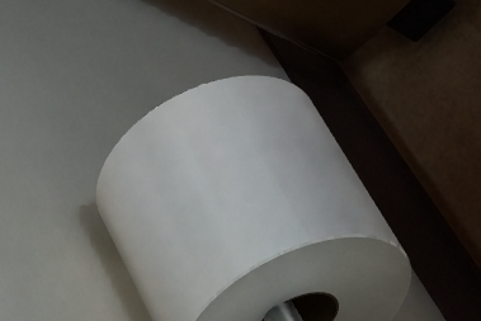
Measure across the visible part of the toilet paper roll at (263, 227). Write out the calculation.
Physical size ≈ 11.4 cm
Edge pixels: (138, 290), (360, 179)
Size in the image = √((360 - 138)² + (290 - 179)²) = 248 px
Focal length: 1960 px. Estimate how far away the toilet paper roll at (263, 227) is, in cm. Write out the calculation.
Depth = focal length × physical size / size in the image = 1960 × 11.4 / 248 = 90.1 cm
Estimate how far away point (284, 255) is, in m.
0.858
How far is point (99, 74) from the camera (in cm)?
115.1
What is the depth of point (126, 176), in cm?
91.7
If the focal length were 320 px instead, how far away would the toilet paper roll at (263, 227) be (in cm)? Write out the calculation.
Depth = focal length × physical size / size in the image = 320 × 11.4 / 248 = 14.7 cm
